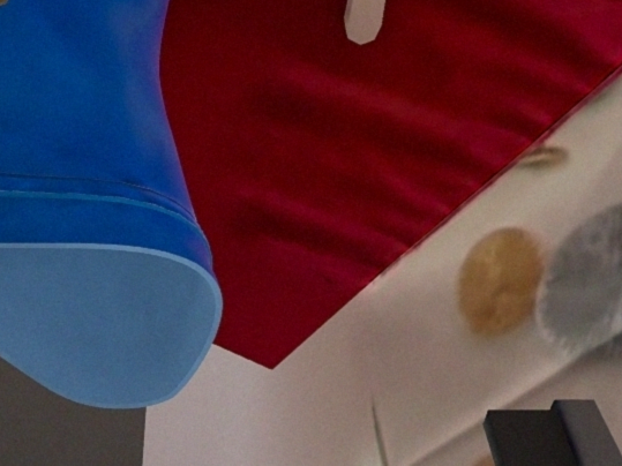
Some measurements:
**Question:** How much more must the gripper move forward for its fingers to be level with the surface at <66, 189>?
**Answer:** 54 mm.

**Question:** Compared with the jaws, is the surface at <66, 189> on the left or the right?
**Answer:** Left.

